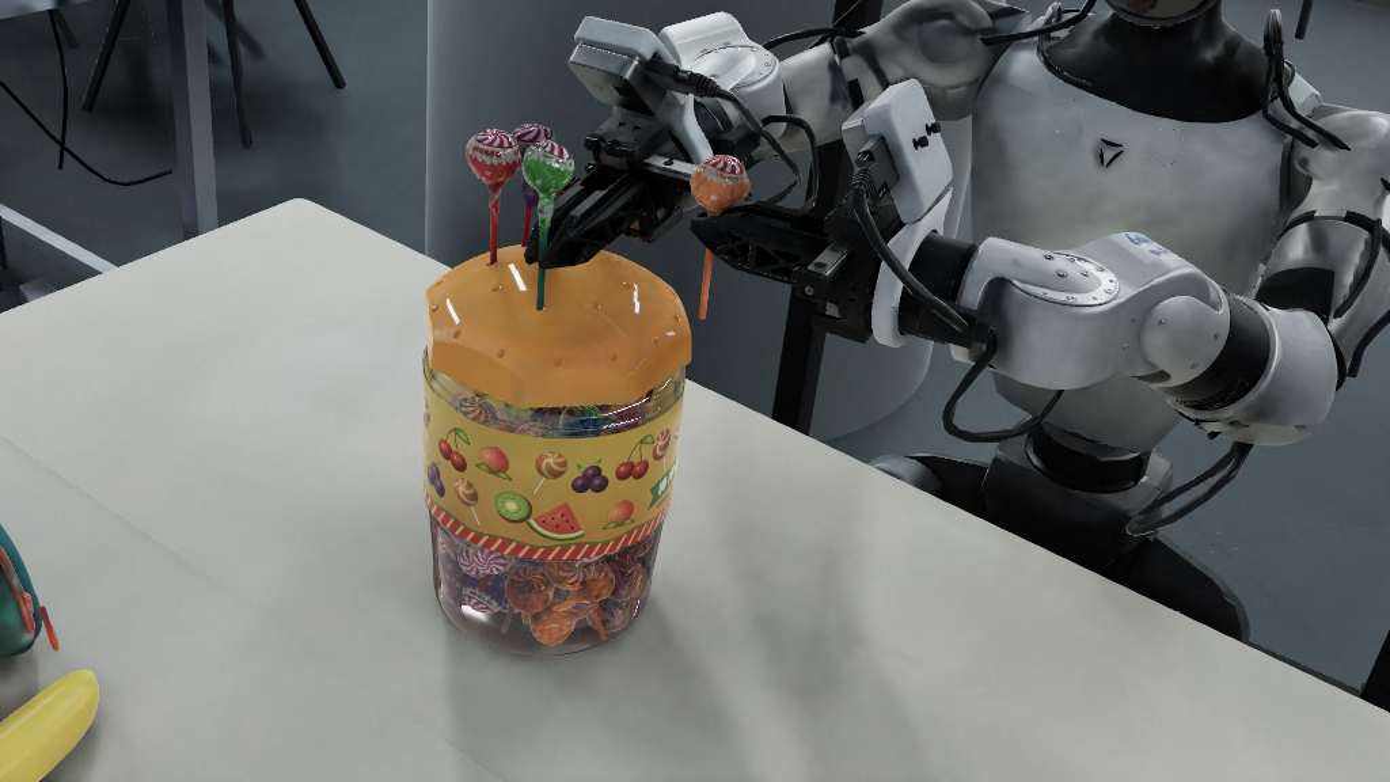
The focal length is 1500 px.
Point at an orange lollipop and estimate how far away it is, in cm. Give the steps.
Location: (714, 186)
Opposite edges: (695, 199), (743, 167)
Apparent size = √((743 - 695)² + (199 - 167)²) = 58 px
Real size ≈ 2.8 cm
Distance = focal length × real size / apparent size = 1500 × 2.8 / 58 = 72.4 cm
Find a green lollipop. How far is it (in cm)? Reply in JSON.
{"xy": [540, 162], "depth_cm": 75.4}
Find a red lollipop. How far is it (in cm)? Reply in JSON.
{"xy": [502, 151], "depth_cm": 78.2}
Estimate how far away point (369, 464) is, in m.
1.038
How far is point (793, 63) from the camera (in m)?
1.042
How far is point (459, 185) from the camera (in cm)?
253.0
